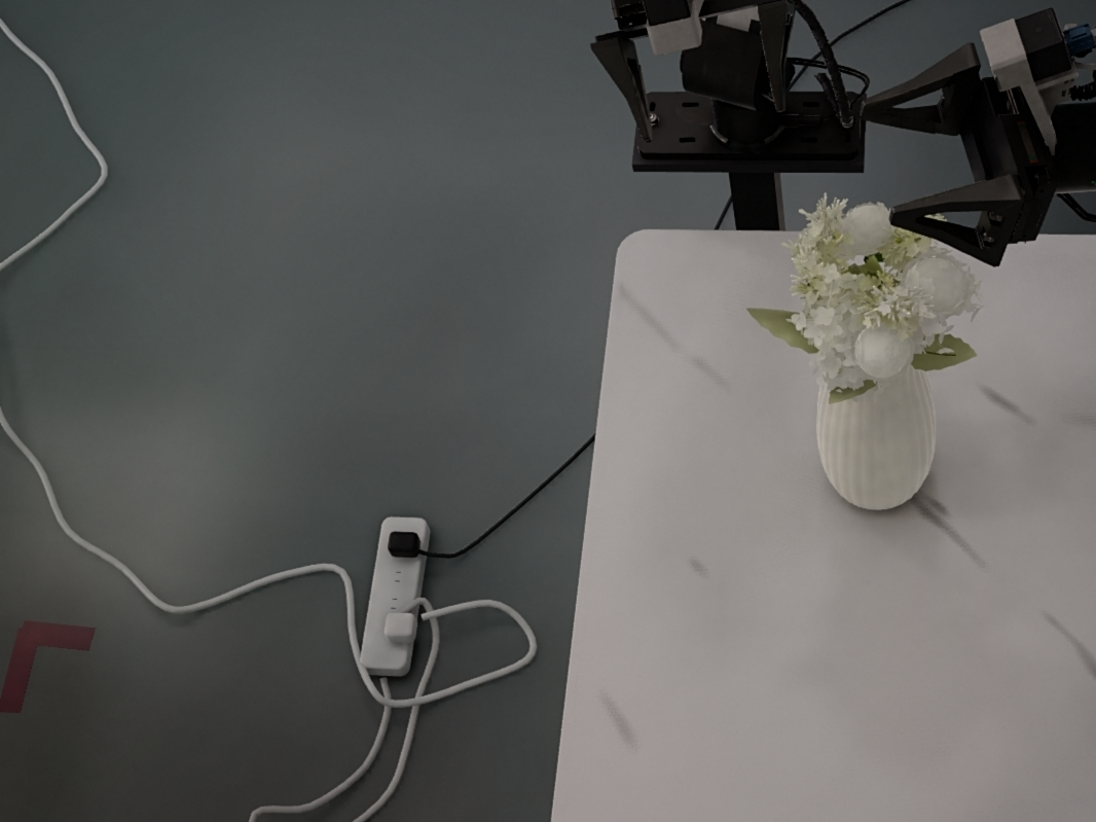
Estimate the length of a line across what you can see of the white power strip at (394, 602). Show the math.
True size ≈ 20.5 cm
Edges: (383, 675), (408, 517)
Size in the image = √((408 − 383)² + (675 − 517)²) = 160 px
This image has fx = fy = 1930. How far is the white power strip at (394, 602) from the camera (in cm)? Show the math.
Depth = focal length × true size ÷ size in the image = 1930 × 20.5 ÷ 160 = 247.3 cm
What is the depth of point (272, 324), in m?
2.60
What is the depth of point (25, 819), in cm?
230.3
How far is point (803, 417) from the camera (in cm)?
161.8
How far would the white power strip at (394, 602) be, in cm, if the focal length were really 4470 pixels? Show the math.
Depth = focal length × true size ÷ size in the image = 4470 × 20.5 ÷ 160 = 572.7 cm
